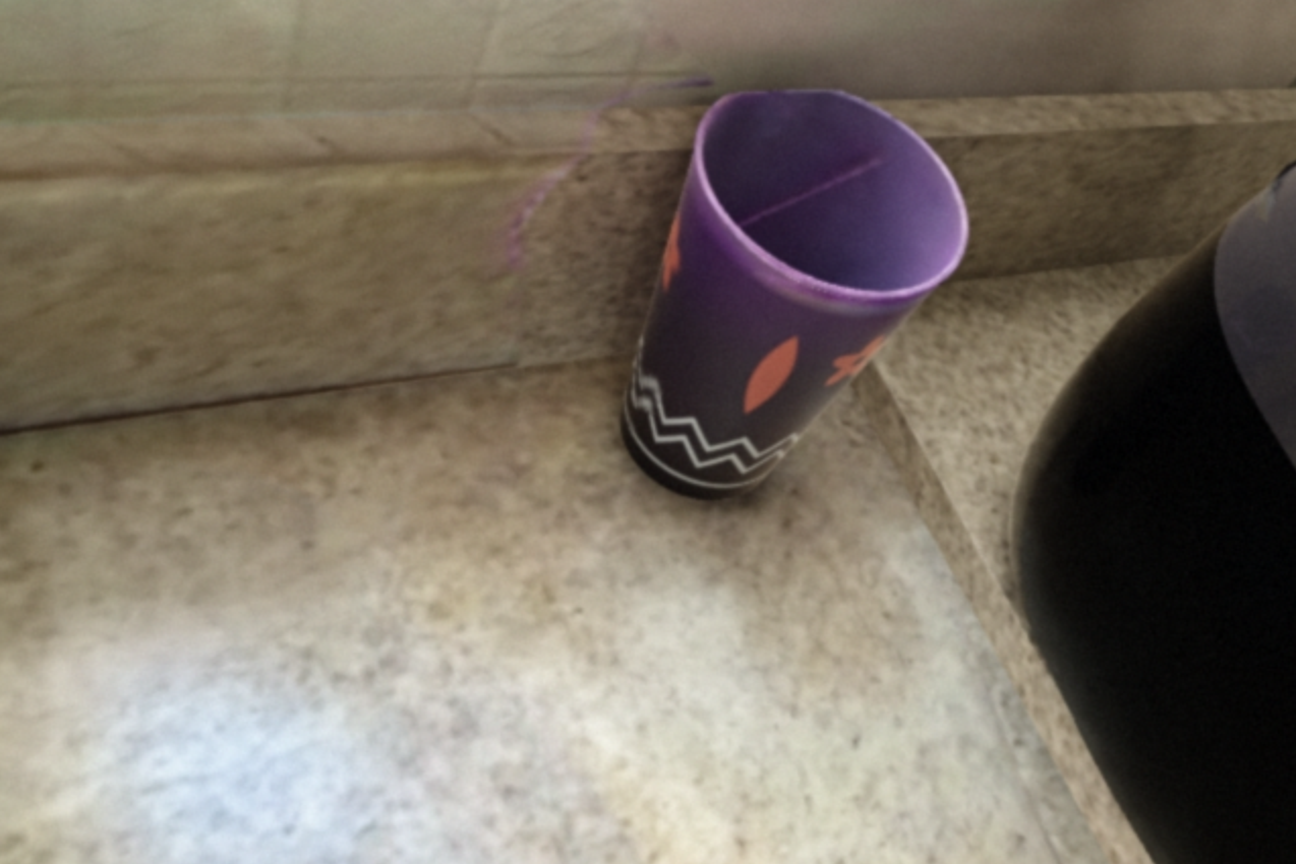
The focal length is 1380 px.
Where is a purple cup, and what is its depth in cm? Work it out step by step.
Pixel: (782, 196)
Edge pixels: (618, 422), (897, 118)
Size in pixels = √((897 - 618)² + (422 - 118)²) = 413 px
Real size ≈ 14.7 cm
Distance from the camera = focal length · real size / size in pixels = 1380 · 14.7 / 413 = 49.1 cm
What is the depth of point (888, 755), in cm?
45.8
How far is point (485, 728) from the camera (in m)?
0.413
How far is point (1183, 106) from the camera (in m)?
0.578
